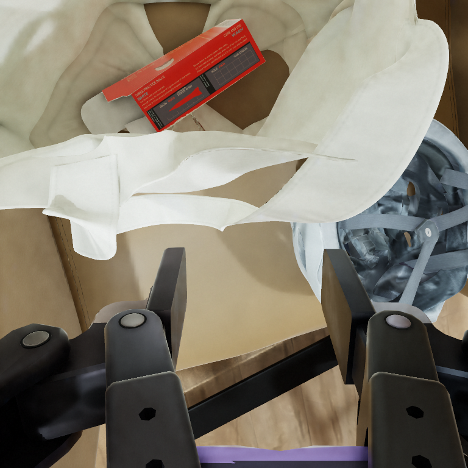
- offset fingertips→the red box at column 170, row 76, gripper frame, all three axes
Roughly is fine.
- 0.07 m to the left; 0.04 m up; 0.32 m forward
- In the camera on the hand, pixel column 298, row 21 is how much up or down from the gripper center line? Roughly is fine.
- 0.09 m up
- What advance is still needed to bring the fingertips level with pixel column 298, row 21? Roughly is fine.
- roughly 0.41 m
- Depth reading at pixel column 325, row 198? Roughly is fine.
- roughly 0.19 m
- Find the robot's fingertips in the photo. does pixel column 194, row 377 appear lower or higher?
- lower
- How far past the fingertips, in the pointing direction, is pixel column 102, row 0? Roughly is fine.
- roughly 0.35 m
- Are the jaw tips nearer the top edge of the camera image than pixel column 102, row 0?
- no
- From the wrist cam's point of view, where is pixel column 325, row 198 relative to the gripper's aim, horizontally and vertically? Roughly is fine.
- 0.03 m to the right; 0.00 m up
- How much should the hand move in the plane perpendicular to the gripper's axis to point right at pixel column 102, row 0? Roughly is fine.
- 0.13 m to the left; 0.11 m up
